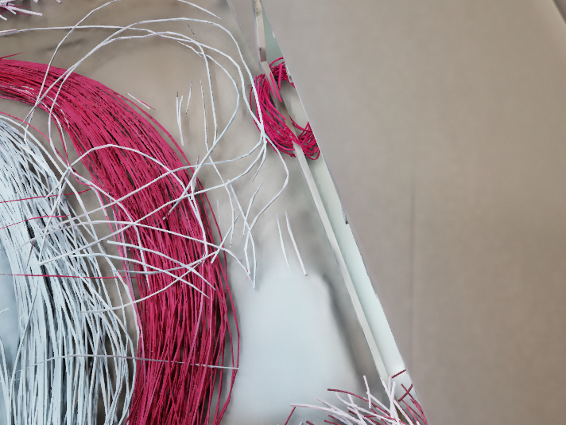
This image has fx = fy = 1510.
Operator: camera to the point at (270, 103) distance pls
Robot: 97.9 cm.
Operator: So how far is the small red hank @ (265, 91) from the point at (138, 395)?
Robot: 23.4 cm.
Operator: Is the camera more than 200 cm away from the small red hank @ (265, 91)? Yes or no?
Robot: No.
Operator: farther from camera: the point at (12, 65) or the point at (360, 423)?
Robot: The point at (12, 65).
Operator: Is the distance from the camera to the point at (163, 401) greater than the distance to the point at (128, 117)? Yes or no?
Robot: No.
